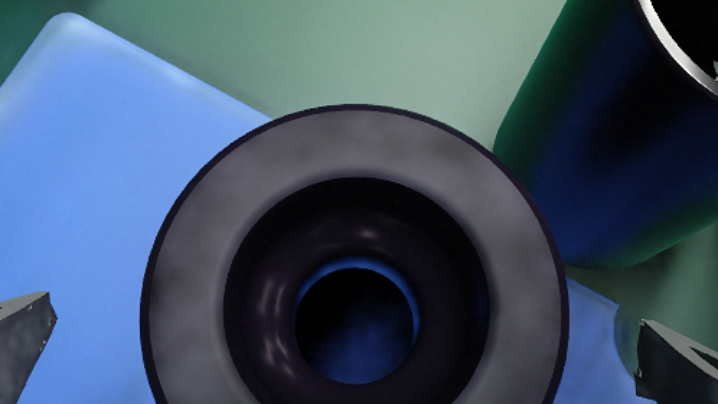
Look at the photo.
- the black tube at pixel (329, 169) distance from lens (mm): 112
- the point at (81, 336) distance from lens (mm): 218
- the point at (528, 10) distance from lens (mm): 243
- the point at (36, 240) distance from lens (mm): 223
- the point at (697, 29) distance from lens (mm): 196
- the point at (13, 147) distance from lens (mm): 229
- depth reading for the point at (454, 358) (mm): 116
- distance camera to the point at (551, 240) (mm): 111
